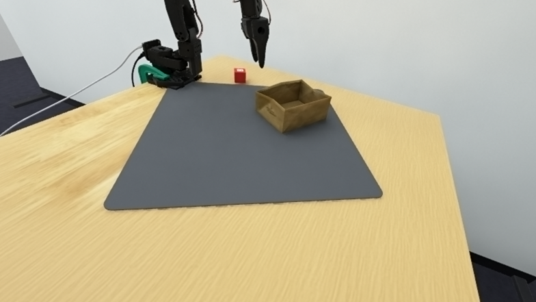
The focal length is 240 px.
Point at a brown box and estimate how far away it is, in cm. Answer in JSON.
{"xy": [306, 104], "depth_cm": 47.1}
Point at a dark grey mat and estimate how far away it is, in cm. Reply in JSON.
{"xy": [200, 146], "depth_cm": 41.1}
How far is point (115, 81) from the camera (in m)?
1.401
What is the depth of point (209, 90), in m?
0.578
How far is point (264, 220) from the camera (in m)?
0.316
